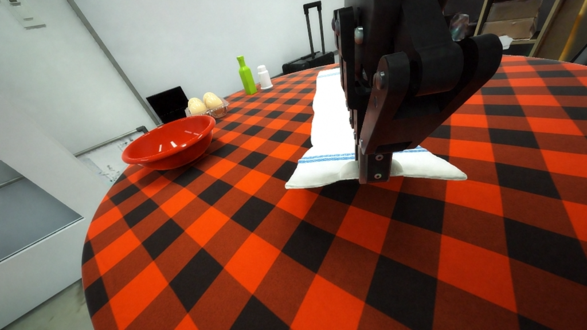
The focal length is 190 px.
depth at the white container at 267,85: 67 cm.
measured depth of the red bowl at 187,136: 41 cm.
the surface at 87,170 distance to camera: 95 cm.
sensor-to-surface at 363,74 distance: 9 cm.
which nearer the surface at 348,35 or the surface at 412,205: The surface at 348,35.
